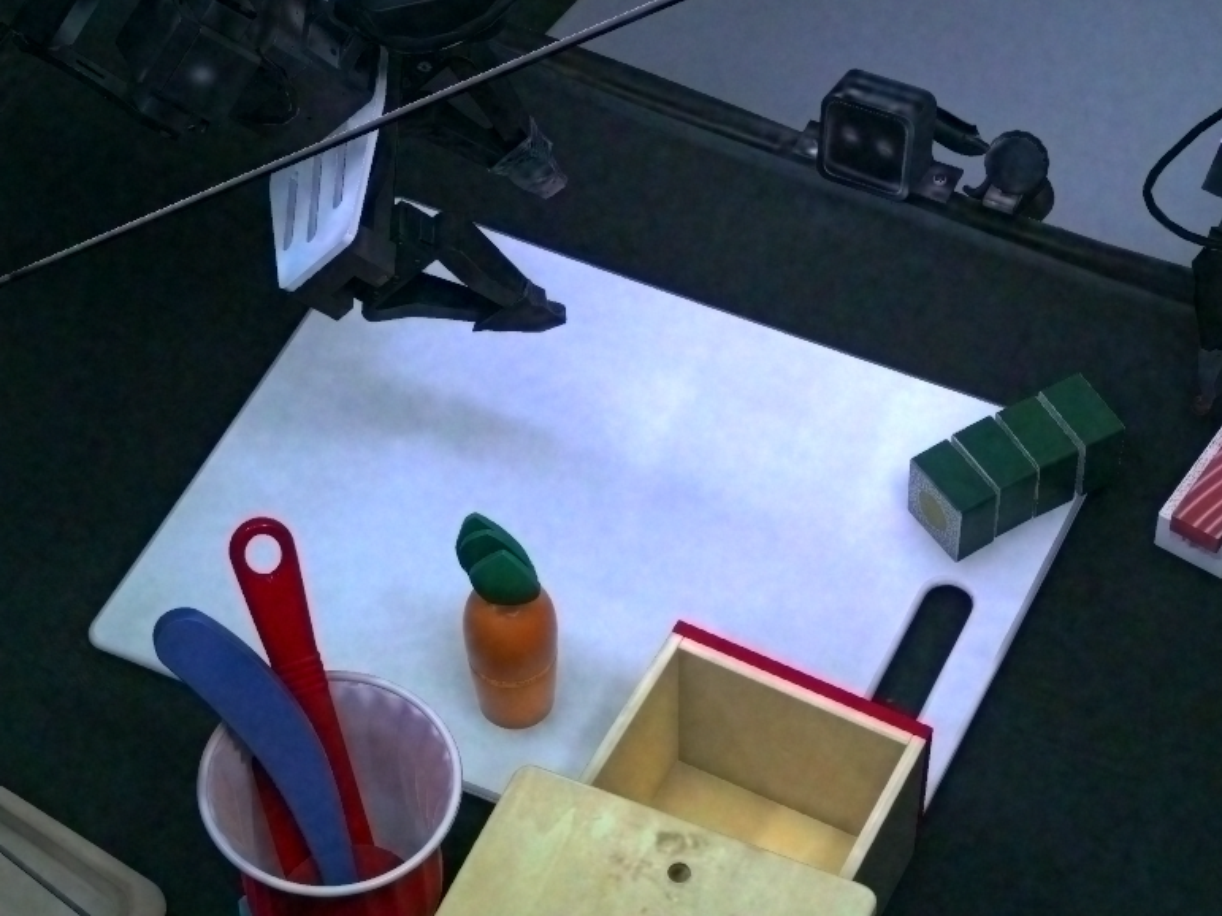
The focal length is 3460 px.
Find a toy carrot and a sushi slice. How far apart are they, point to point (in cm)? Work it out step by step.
Toy carrot: at (506, 614), depth ≈ 139.9 cm
Sushi slice: at (996, 454), depth ≈ 150.3 cm
Offset in the image plane ≈ 21.3 cm
Depth offset = 150.3 - 139.9 = 10.4 cm
Distance = sqrt(offset in the image plane^2 + depth offset^2) = sqrt(21.3^2 + 10.4^2) = 23.7 cm
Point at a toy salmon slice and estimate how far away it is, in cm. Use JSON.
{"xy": [1219, 514], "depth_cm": 149.6}
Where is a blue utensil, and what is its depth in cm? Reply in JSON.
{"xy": [208, 641], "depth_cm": 130.4}
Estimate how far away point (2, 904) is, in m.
1.402
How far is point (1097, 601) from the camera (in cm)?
150.8
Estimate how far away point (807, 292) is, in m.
1.615
